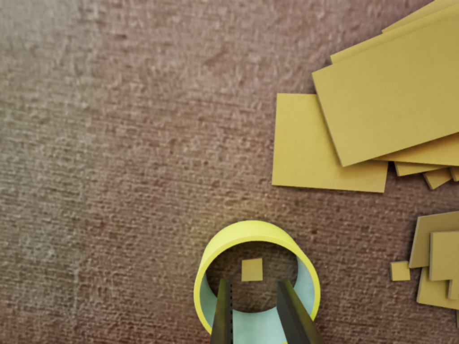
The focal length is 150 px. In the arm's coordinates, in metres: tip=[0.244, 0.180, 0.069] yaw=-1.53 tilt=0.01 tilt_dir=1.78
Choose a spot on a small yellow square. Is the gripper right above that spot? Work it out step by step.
Small yellow square: at (401, 269)
Spot straight below the gripper: (250, 271)
Error right in the picture ≈ 0.120 m
Error up in the picture ≈ 0.002 m
Picture right, in the arm's axes = (cos(yaw), sin(yaw)) = (cos(-1.53), sin(-1.53)) = (0.041, -0.999)
Picture up, in the arm's axes = (-sin(yaw), cos(yaw)) = (0.999, 0.041)
Move = error right * picture right + error up * picture up = 0.120 * (0.041, -0.999) + 0.002 * (0.999, 0.041) = (0.007, -0.120) m
Target = tip + move = (0.244, 0.180) + (0.007, -0.120) = (0.251, 0.060) m
Length of the move = sqrt(0.007^2 + (-0.120)^2) = 0.120 m
Lined up (within 0.02 m)? 0.120 >= 0.02, so no
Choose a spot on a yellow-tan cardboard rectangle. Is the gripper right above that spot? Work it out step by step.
Yellow-tan cardboard rectangle: at (419, 247)
Spot straight below the gripper: (250, 271)
Error right in the picture ≈ 0.128 m
Error up in the picture ≈ 0.023 m
Picture right, in the arm's axes = (cos(yaw), sin(yaw)) = (cos(-1.53), sin(-1.53)) = (0.041, -0.999)
Picture up, in the arm's axes = (-sin(yaw), cos(yaw)) = (0.999, 0.041)
Move = error right * picture right + error up * picture up = 0.128 * (0.041, -0.999) + 0.023 * (0.999, 0.041) = (0.028, -0.127) m
Target = tip + move = (0.244, 0.180) + (0.028, -0.127) = (0.272, 0.053) m
Length of the move = sqrt(0.028^2 + (-0.127)^2) = 0.130 m
Lined up (within 0.02 m)? 0.130 >= 0.02, so no
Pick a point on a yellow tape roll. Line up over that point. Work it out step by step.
Yellow tape roll: at (204, 300)
Spot straight below the gripper: (250, 271)
Error right in the picture ≈ -0.035 m
Error up in the picture ≈ -0.011 m
Picture right, in the arm's axes = (cos(yaw), sin(yaw)) = (cos(-1.53), sin(-1.53)) = (0.041, -0.999)
Picture up, in the arm's axes = (-sin(yaw), cos(yaw)) = (0.999, 0.041)
Move = error right * picture right + error up * picture up = -0.035 * (0.041, -0.999) + (-0.011) * (0.999, 0.041) = (-0.012, 0.035) m
Target = tip + move = (0.244, 0.180) + (-0.012, 0.035) = (0.232, 0.215) m
Length of the move = sqrt((-0.012)^2 + 0.035^2) = 0.037 m
Lined up already (within 0.02 m)? 0.037 >= 0.02, so no
